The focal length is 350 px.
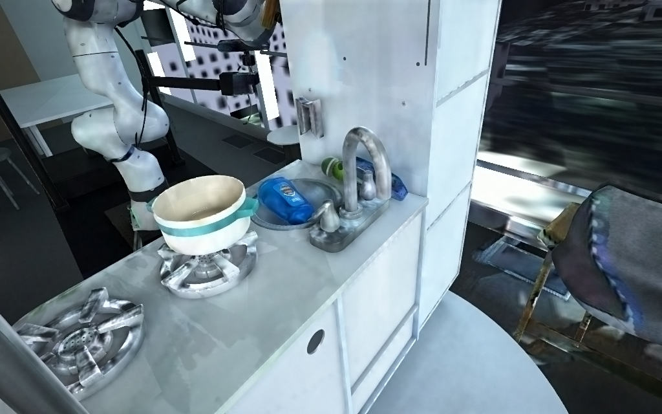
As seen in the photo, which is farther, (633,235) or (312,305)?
(633,235)

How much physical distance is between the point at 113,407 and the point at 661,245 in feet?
4.014

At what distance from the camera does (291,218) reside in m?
0.593

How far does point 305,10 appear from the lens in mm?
568

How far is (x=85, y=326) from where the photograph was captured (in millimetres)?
408

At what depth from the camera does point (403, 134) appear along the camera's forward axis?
22.19 inches

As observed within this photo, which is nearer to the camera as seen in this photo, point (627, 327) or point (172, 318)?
point (172, 318)

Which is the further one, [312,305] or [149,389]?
[312,305]

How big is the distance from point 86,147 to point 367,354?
95.5 cm

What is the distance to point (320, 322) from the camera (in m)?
0.450

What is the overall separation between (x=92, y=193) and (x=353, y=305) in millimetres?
1471

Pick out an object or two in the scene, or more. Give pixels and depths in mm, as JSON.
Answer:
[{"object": "blue detergent bottle", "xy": [291, 204], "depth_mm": 597}, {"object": "cream pot", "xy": [192, 226], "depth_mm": 438}, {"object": "lounge chair", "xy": [602, 268], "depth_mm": 1121}]

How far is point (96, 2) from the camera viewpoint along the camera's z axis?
0.823m

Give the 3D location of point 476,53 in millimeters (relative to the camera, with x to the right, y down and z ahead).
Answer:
(247, -260, 599)

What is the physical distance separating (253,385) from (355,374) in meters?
0.273

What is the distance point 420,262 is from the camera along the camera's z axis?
0.675m

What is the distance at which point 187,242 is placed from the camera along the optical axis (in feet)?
1.489

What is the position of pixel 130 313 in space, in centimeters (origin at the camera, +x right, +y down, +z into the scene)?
(-22.5, 11.9, 39.7)
